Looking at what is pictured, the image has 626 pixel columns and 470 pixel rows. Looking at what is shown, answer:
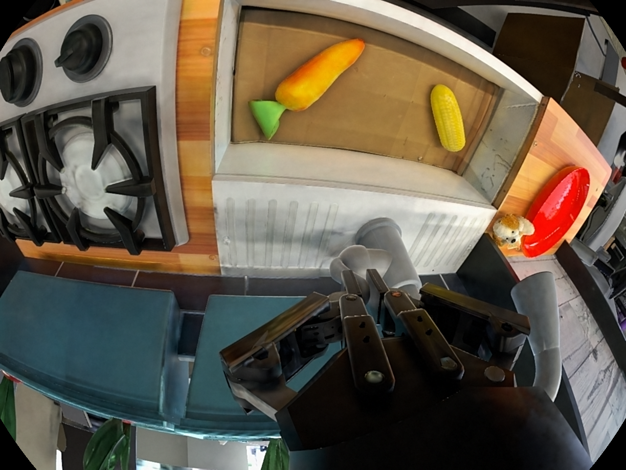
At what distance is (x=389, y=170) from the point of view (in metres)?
0.269

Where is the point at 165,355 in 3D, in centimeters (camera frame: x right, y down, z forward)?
(-11.1, 9.0, 14.9)

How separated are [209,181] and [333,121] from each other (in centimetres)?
15.5

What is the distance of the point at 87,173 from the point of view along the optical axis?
5.23 inches

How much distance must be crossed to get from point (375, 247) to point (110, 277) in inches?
11.51

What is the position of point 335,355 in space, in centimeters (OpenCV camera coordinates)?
(0.9, 4.7, 8.9)

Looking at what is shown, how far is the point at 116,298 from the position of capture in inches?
6.73

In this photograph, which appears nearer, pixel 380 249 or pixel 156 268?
pixel 380 249

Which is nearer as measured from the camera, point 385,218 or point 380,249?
point 380,249

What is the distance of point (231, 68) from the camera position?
0.194 m

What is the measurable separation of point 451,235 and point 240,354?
27.9cm

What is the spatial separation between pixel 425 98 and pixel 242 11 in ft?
0.722

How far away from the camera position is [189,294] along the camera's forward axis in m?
0.232

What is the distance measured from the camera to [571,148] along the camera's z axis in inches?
7.86

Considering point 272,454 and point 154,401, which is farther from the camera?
point 272,454

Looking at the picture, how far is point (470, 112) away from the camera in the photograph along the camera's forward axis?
260 millimetres

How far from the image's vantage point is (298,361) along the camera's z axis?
0.337 ft
